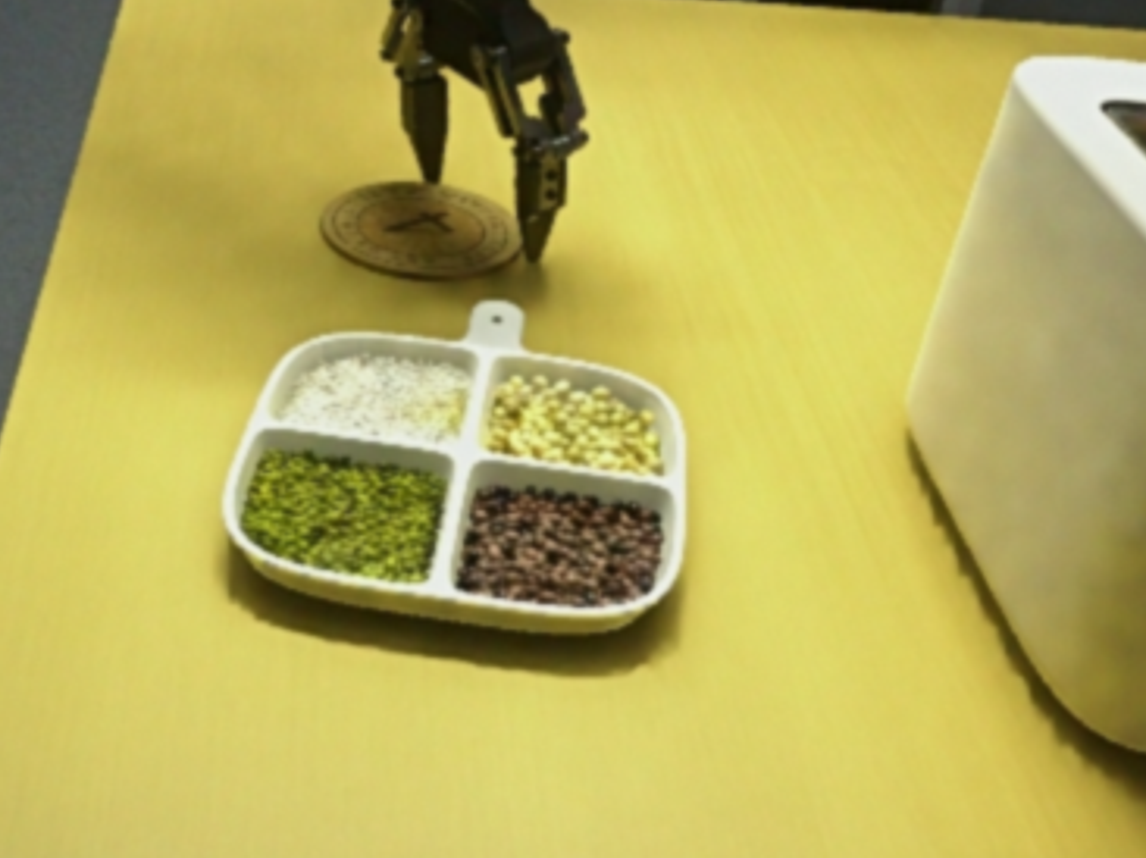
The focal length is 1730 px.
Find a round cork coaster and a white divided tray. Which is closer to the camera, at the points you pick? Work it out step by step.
Round cork coaster: at (361, 227), depth: about 83.9 cm
White divided tray: at (464, 461), depth: about 64.9 cm
Compare the depths: 64.9 < 83.9
Answer: white divided tray
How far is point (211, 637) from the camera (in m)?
0.580
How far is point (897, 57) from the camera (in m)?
1.132
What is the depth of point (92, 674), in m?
0.559
